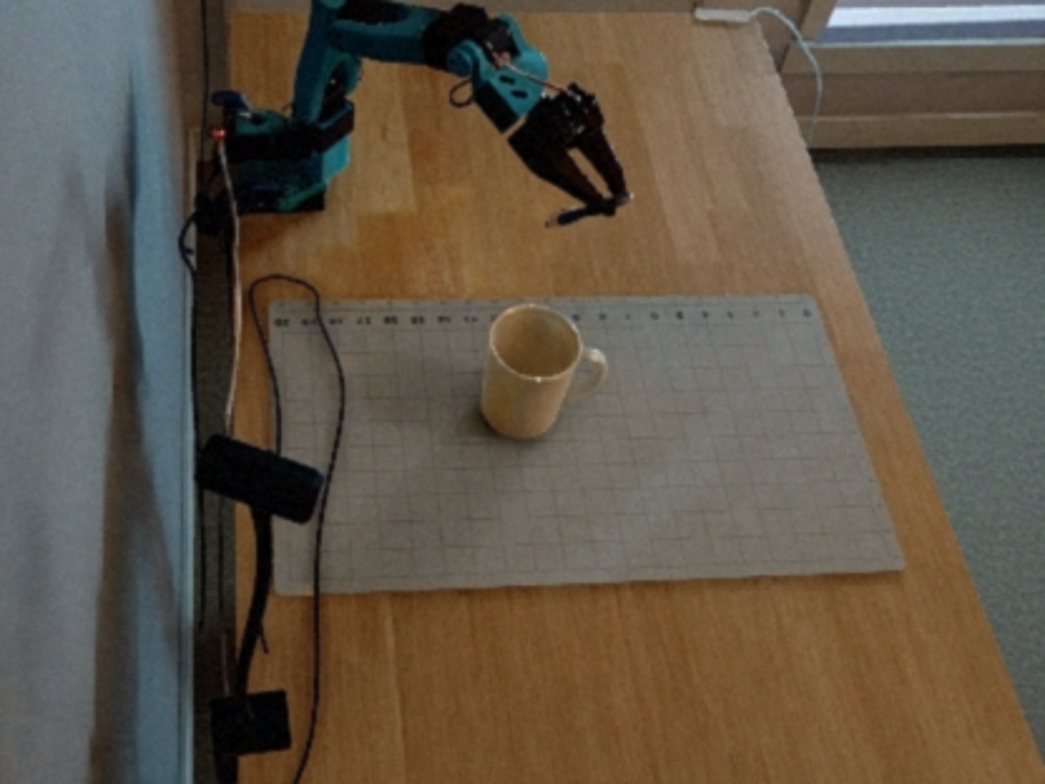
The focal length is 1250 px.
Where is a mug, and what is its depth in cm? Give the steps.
Location: (521, 353)
Opposite edges: (485, 415), (573, 326)
Size in pixels = sqrt((573 - 485)^2 + (415 - 326)^2) = 125 px
Real size ≈ 11.2 cm
Distance from the camera = focal length * real size / size in pixels = 1250 * 11.2 / 125 = 112.0 cm
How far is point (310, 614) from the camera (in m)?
1.00
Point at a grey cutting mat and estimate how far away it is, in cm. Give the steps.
Location: (729, 395)
Opposite edges: (339, 447), (863, 440)
Size in pixels = sqrt((863 - 339)^2 + (447 - 440)^2) = 524 px
Real size ≈ 47.4 cm
Distance from the camera = focal length * real size / size in pixels = 1250 * 47.4 / 524 = 113.1 cm
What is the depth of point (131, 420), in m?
1.33
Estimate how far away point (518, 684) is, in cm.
97.9
